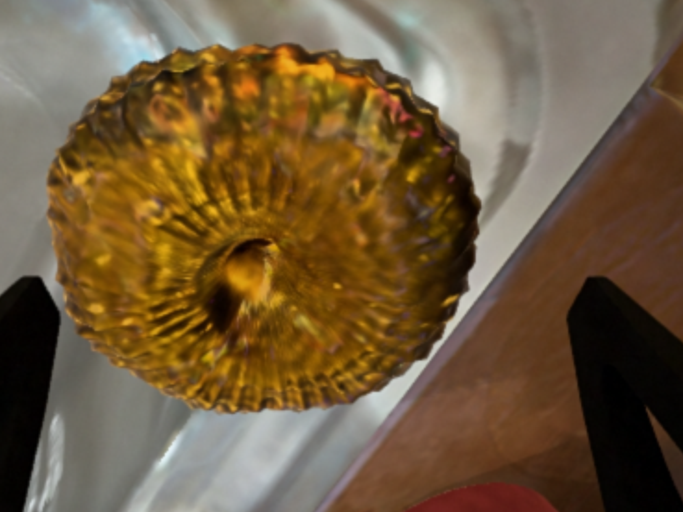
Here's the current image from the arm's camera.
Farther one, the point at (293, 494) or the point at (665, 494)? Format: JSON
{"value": "point at (293, 494)"}

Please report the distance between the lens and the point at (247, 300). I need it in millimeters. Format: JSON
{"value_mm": 123}

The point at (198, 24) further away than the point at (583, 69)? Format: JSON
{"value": false}

